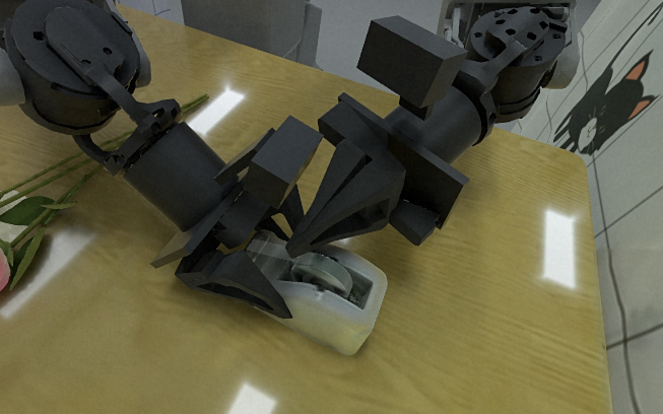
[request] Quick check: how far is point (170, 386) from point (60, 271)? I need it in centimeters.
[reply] 13.5
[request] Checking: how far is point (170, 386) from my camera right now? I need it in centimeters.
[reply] 23.4
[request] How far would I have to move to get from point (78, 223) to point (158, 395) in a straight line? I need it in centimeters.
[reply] 17.2
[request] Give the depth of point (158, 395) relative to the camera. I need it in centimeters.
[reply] 22.9
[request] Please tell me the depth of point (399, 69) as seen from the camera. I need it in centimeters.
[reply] 17.2
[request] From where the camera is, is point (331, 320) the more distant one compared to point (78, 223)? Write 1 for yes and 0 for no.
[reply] 0
